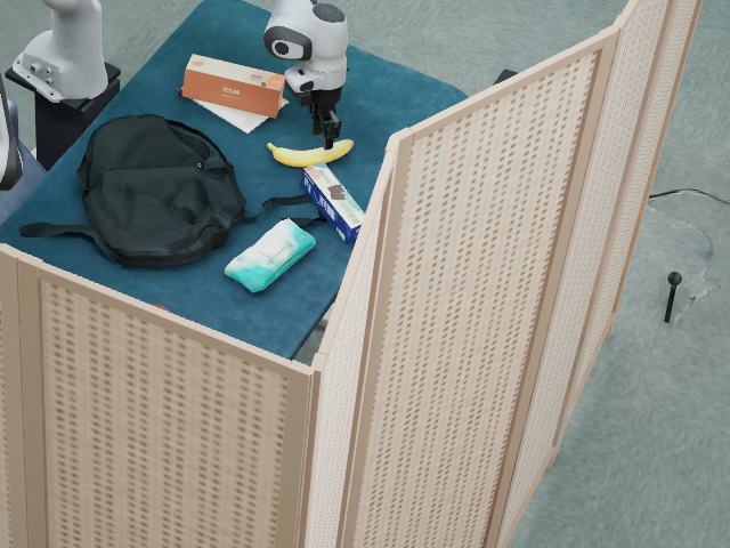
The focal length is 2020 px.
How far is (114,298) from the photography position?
290.2cm

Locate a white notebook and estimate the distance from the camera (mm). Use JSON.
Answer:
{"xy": [243, 120], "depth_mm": 4644}

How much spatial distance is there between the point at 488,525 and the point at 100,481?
1.39 metres

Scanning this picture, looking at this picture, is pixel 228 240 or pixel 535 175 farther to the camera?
pixel 228 240

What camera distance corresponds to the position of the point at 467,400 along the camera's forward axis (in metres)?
3.97

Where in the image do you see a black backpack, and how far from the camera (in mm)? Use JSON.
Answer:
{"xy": [154, 196], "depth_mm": 4398}

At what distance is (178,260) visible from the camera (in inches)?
169.17

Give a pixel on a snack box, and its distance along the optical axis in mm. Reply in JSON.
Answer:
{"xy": [332, 199], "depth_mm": 4428}

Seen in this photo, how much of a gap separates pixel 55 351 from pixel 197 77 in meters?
1.68

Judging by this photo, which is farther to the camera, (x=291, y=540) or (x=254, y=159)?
(x=254, y=159)

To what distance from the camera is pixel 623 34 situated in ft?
11.41

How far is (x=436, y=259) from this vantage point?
139.08 inches

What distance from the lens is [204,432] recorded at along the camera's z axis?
9.996ft

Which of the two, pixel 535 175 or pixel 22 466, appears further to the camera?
pixel 535 175

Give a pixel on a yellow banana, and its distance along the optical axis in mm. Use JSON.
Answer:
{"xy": [311, 159], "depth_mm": 4541}

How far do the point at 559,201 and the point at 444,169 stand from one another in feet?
1.35

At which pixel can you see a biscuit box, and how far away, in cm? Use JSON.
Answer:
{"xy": [266, 102], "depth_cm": 463.8}

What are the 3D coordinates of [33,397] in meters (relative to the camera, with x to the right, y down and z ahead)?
(-0.515, 0.192, 3.149)

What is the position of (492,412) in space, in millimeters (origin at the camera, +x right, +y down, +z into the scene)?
(257, 280, 4085)

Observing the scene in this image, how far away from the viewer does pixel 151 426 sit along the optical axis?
309.4cm

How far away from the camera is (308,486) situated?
9.971 ft

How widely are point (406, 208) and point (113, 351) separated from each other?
0.61 metres
